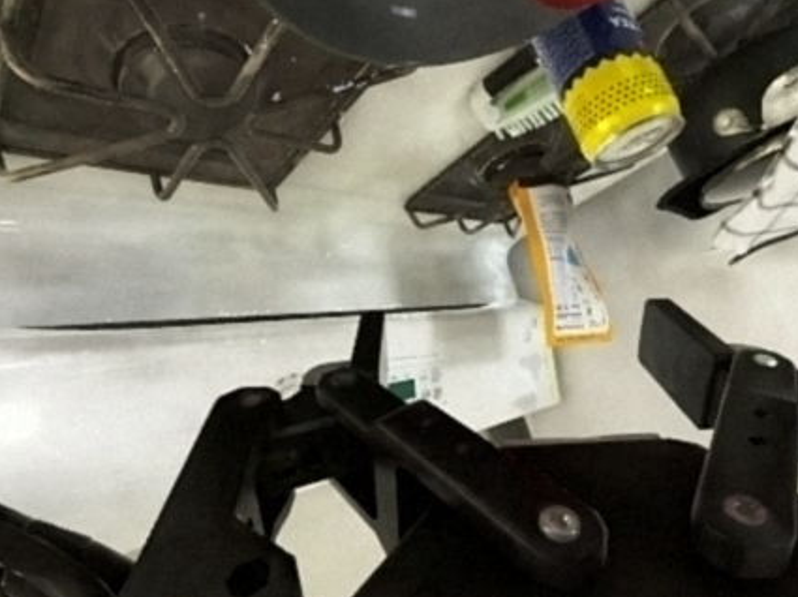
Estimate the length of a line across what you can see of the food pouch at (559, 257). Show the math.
True span: about 18.6 cm
Edges: (539, 174), (581, 343)
Apparent span = sqrt((581 - 539)^2 + (343 - 174)^2) = 174 px
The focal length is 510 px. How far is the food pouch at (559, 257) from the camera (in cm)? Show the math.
Distance from the camera = focal length * true span / apparent span = 510 * 18.6 / 174 = 54.5 cm
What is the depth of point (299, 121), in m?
0.433
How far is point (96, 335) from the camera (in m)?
0.369
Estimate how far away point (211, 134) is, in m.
0.386
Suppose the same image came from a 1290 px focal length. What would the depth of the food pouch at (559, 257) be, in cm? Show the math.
Distance from the camera = focal length * true span / apparent span = 1290 * 18.6 / 174 = 137.9 cm
